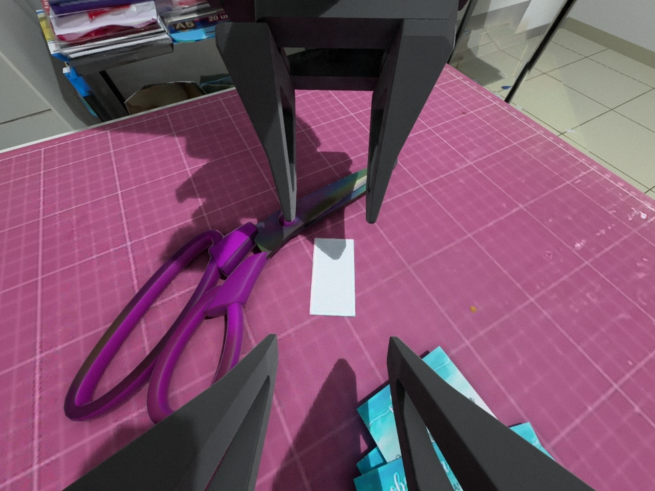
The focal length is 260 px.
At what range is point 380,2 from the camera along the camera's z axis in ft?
0.290

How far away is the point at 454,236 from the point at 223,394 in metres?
0.160

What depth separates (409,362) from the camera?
0.079 meters

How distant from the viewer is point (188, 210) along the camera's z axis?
18.1cm

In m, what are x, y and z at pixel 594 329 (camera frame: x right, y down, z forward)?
(0.146, 0.046, 0.141)

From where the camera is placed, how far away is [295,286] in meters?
0.153

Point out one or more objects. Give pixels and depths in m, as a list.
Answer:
- white paper rectangle [325, 298]: 0.148 m
- purple-handled scissors [276, 235]: 0.160 m

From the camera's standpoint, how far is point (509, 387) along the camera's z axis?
0.415 ft

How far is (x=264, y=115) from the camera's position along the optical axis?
0.340 feet

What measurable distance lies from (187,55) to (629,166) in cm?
212.9

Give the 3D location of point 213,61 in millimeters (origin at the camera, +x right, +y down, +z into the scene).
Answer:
(-487, -786, 1102)

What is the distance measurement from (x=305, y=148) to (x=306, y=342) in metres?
0.154

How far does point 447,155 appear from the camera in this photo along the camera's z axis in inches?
8.30

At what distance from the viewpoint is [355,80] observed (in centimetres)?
13.9

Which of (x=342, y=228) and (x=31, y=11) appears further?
(x=31, y=11)

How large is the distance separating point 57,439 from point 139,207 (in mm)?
132

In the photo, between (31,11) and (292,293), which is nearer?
(292,293)

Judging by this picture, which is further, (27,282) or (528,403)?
(27,282)
